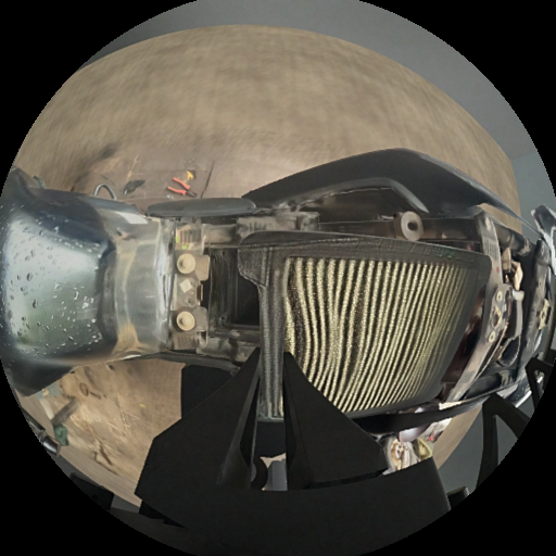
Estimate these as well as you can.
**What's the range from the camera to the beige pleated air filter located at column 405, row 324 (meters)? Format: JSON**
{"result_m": 0.090}

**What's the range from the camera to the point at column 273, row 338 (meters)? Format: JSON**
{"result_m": 0.094}

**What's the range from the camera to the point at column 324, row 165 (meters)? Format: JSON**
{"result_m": 0.238}

